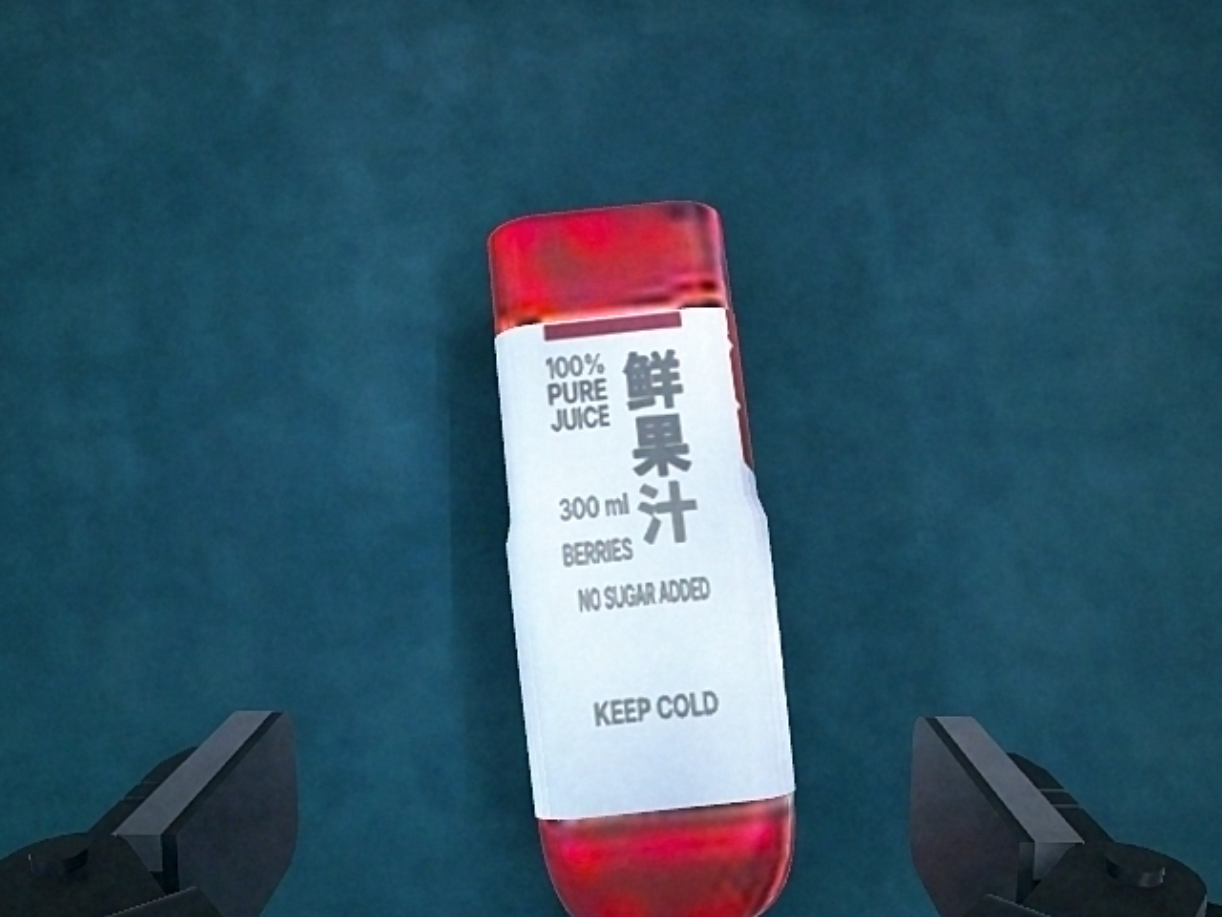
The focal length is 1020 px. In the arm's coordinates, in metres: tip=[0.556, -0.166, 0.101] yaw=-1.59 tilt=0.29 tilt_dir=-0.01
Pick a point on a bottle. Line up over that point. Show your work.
Bottle: pixel (653, 434)
Where the gripper would land: (609, 719)
Gap right in the picture ≈ 0.010 m
Gap up in the picture ≈ 0.061 m
Picture right, in the arm's axes = (cos(yaw), sin(yaw)) = (cos(-1.59), sin(-1.59)) = (-0.019, -1.000)
Picture up, in the arm's axes = (-sin(yaw), cos(yaw)) = (1.000, -0.019)
Move = gap right · picture right + gap up · picture up = 0.010 · (-0.019, -1.000) + 0.061 · (1.000, -0.019) = (0.061, -0.011) m
New position = tip + move = (0.556, -0.166) + (0.061, -0.011) = (0.617, -0.177) m
Length of the move = √(0.061² + (-0.011)²) = 0.062 m
Lined up before the move (within 0.02 m)? 0.062 ≥ 0.02, so no
